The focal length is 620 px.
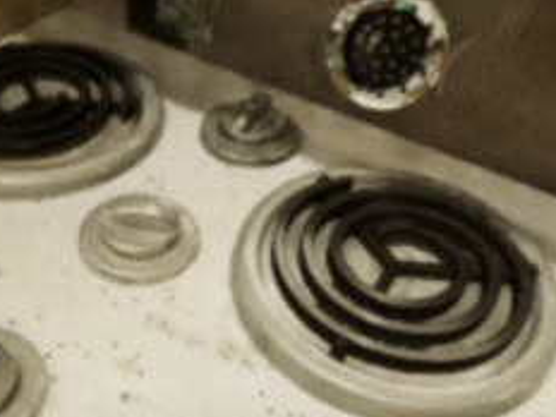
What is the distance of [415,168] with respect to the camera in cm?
33.0

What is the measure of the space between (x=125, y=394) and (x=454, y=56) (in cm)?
21.9

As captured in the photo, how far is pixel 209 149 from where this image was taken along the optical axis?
318mm

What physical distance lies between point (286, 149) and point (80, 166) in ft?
0.34

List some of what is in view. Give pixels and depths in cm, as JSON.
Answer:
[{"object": "hanging utensil", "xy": [387, 10], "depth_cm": 25.5}]

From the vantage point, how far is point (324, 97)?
1.183 feet

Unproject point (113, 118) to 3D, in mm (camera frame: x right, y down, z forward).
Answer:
(-90, -48, 325)

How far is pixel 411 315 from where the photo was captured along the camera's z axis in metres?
0.24

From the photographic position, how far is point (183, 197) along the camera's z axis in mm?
292

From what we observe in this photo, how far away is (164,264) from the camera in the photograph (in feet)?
0.84

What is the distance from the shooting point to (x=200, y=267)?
261 mm

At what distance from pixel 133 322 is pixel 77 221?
0.06 meters

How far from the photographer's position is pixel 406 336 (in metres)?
0.23

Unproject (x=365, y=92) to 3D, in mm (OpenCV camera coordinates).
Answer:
(34, -47, 268)
